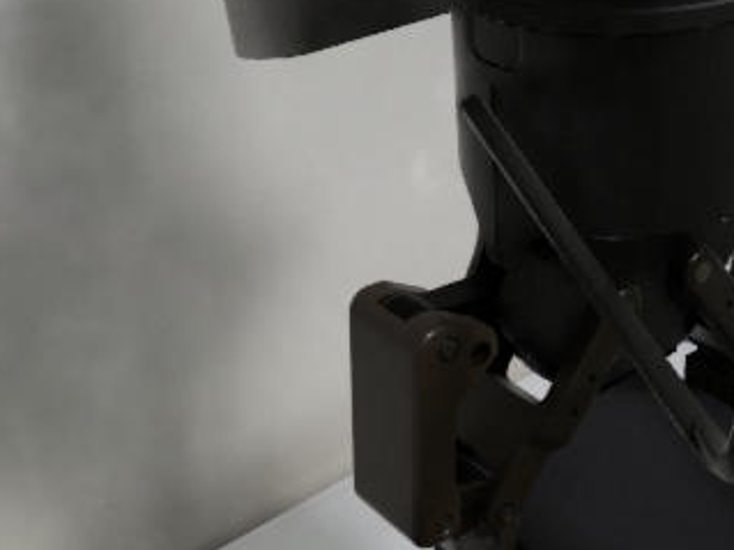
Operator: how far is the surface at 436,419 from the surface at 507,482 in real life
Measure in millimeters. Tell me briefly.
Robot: About 35 millimeters apart.
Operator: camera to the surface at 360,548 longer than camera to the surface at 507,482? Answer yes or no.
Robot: yes
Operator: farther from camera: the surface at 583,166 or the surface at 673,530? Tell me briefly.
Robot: The surface at 673,530 is more distant.
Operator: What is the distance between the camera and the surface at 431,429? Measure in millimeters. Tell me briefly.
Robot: It's 268 millimeters away.
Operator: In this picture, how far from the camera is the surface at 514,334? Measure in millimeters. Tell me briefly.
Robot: Close to 280 millimeters.
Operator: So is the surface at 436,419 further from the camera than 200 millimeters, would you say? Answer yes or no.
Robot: yes
